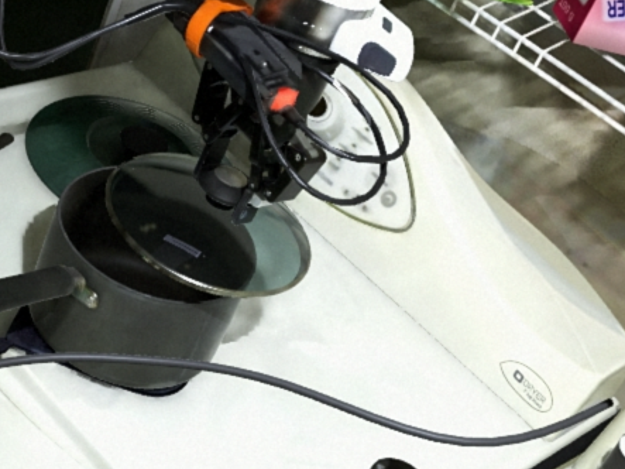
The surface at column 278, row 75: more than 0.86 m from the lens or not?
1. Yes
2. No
1.

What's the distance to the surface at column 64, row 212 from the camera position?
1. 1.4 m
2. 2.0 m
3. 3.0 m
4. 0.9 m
1.

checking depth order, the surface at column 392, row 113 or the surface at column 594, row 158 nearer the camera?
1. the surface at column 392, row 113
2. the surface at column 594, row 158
1.

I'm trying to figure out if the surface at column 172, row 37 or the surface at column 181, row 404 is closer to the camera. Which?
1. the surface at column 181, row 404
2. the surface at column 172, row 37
1.

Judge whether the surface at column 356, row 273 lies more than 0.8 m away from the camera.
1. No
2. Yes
2.

